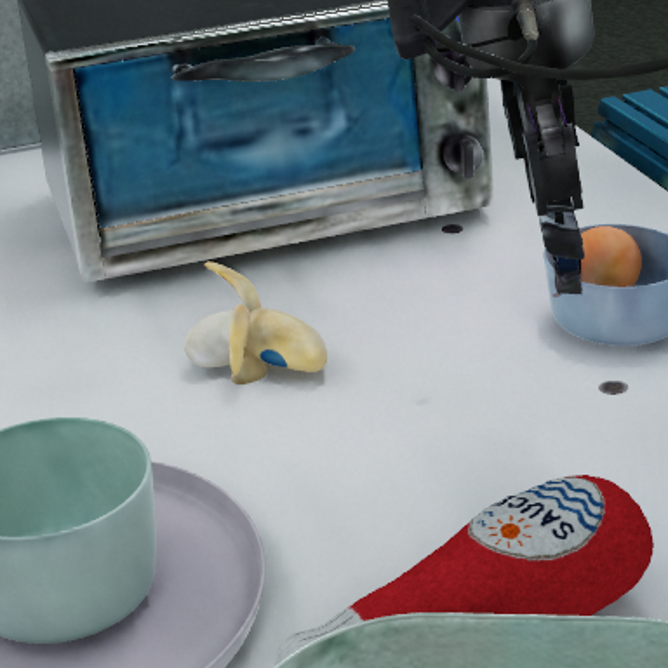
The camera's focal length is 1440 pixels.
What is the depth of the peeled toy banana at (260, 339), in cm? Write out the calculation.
True size ≈ 9.7 cm
Endpoints: (210, 314), (319, 369)
Apparent size = sqrt((319 - 210)^2 + (369 - 314)^2) = 122 px
Depth = focal length * true size / apparent size = 1440 * 9.7 / 122 = 114.5 cm
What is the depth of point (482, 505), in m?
0.93
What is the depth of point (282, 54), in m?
1.15
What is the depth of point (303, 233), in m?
1.27
